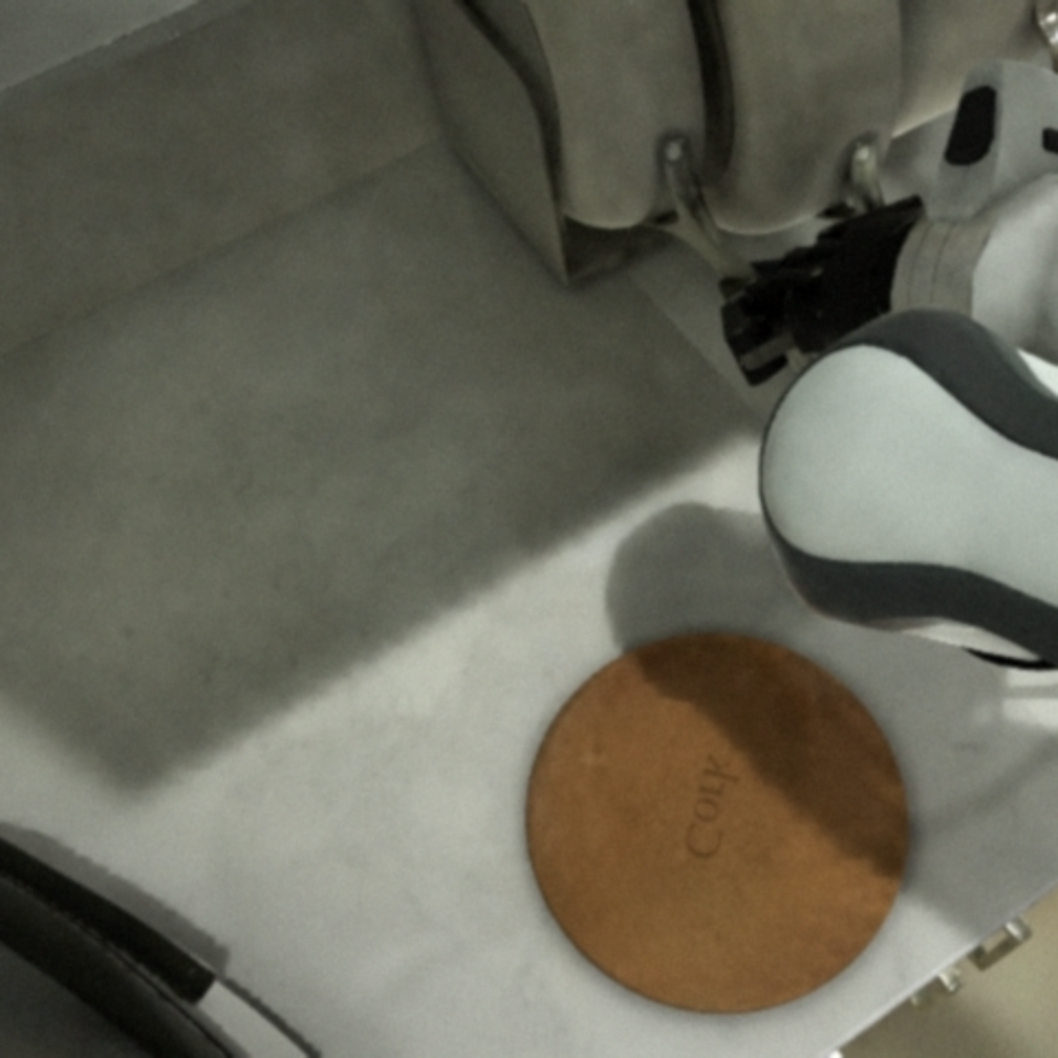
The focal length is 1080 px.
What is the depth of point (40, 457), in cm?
69.5
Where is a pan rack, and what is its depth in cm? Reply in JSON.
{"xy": [483, 135], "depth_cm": 71.6}
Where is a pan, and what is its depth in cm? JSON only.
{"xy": [583, 71], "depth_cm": 55.1}
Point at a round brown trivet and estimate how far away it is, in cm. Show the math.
Location: (743, 869)
Edges: (525, 823), (908, 823)
Apparent size = 908 - 525 = 383 px
True size: about 18.4 cm
Depth = focal length * true size / apparent size = 1080 * 18.4 / 383 = 51.9 cm
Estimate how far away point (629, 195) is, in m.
0.613
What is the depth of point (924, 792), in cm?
52.9
